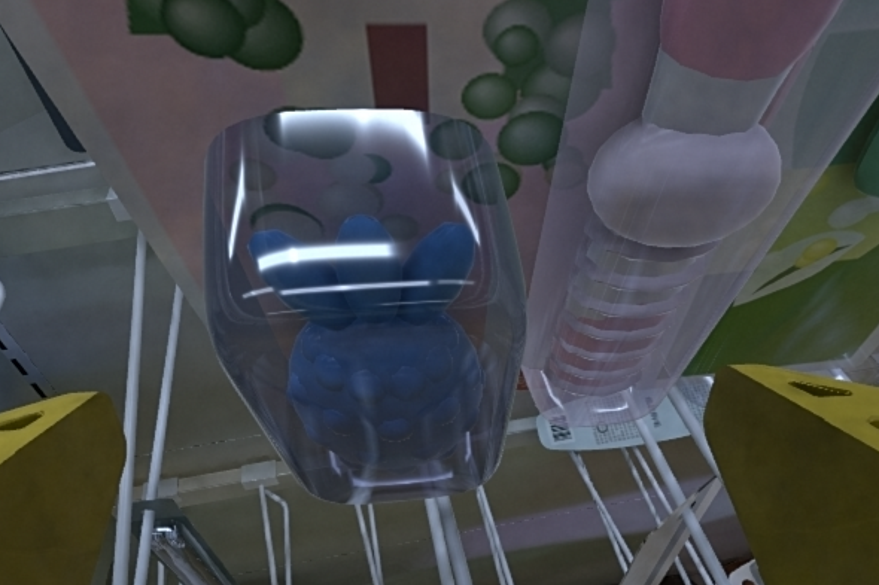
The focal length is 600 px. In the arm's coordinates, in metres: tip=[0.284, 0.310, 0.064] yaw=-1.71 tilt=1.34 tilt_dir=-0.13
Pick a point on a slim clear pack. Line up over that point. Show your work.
Slim clear pack: pixel (198, 566)
Going straight down, the gripper lands at: (413, 430)
Offset right in the image ≈ -0.104 m
Offset up in the image ≈ 0.050 m, ignoring height (the point only appears below the landing spot because of the viewpoint)
Image right, in the arm's axes = (cos(yaw), sin(yaw)) = (cos(-1.71), sin(-1.71)) = (-0.139, -0.990)
Image up, in the arm's axes = (-sin(yaw), cos(yaw)) = (0.990, -0.139)
Move = offset right · image right + offset up · image up = -0.104 · (-0.139, -0.990) + 0.050 · (0.990, -0.139) = (0.064, 0.096) m
Target = tip + move = (0.284, 0.310) + (0.064, 0.096) = (0.348, 0.406) m
Distance to move = √(0.064² + 0.096²) = 0.115 m
Lined up already (within 0.02 m)? 0.115 ≥ 0.02, so no
